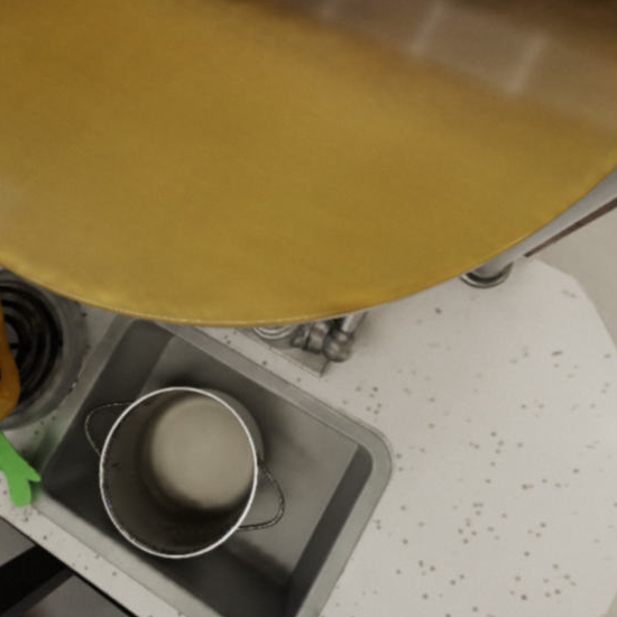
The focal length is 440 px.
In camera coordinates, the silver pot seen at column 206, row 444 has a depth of 41.1 cm.
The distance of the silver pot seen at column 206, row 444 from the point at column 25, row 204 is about 33.6 cm.
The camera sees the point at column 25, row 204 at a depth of 11.3 cm.
